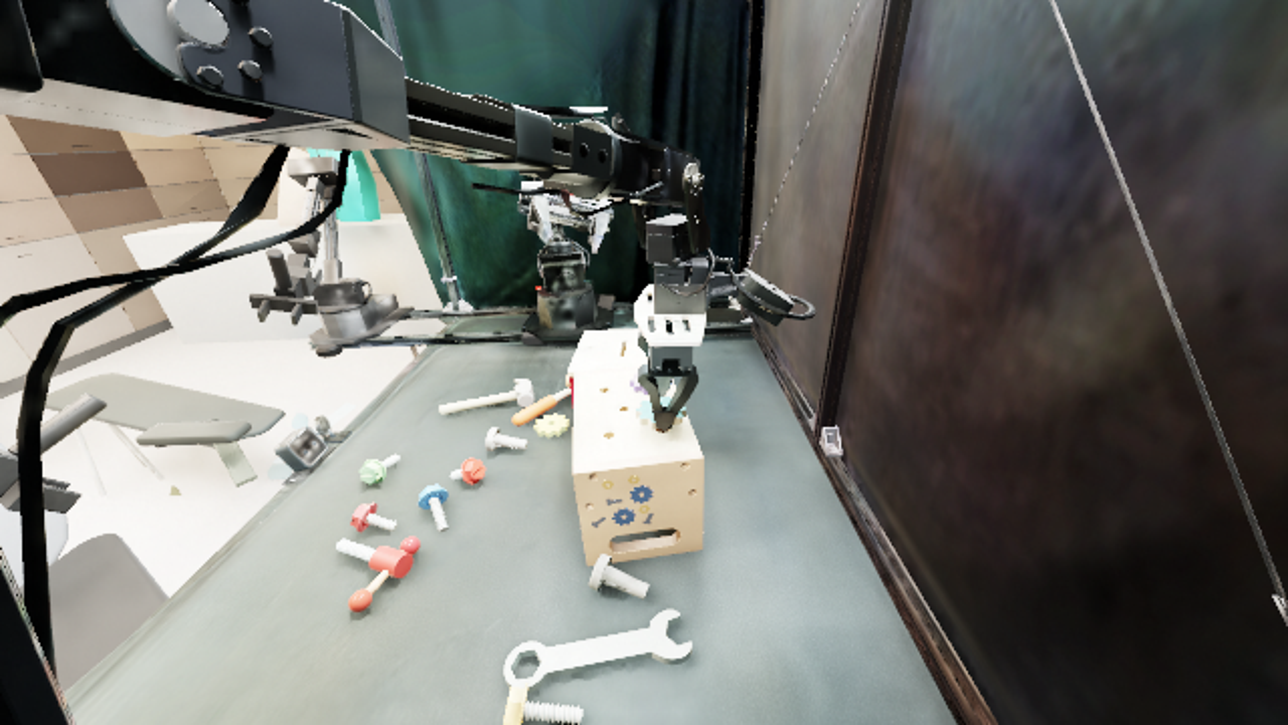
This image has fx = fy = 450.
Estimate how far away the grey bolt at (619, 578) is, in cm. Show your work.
Real span: about 5.6 cm
Edges: (594, 570), (647, 588)
Span in the image = sqrt((647 - 594)^2 + (588 - 570)^2) = 56 px
Distance from the camera = focal length * real span / span in the image = 450 * 5.6 / 56 = 45.0 cm
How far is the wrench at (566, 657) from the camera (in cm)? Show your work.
Real span: about 14.2 cm
Edges: (505, 669), (667, 638)
Span in the image = sqrt((667 - 505)^2 + (669 - 638)^2) = 165 px
Distance from the camera = focal length * real span / span in the image = 450 * 14.2 / 165 = 38.7 cm
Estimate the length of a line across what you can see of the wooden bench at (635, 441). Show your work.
Real span: about 23.7 cm
Edges: (628, 366), (647, 557)
Span in the image = sqrt((647 - 628)^2 + (557 - 366)^2) = 192 px
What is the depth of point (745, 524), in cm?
52.2
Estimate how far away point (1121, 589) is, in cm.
24.0
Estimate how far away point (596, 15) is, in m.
0.90
